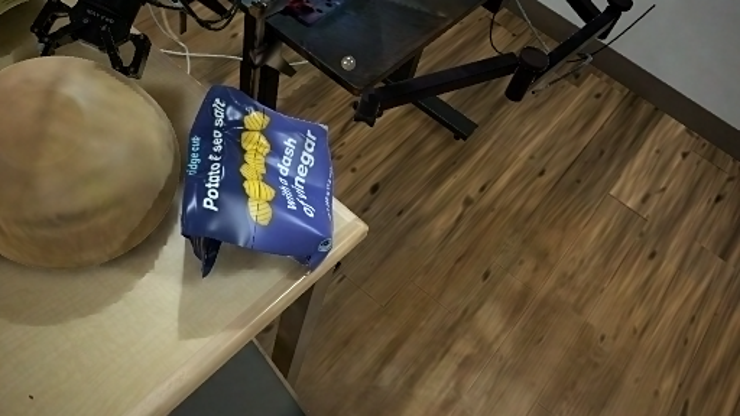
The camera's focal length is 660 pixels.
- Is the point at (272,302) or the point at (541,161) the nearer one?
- the point at (272,302)
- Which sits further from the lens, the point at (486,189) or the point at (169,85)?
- the point at (486,189)
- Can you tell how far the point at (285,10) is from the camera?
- Maybe 112.8 cm.
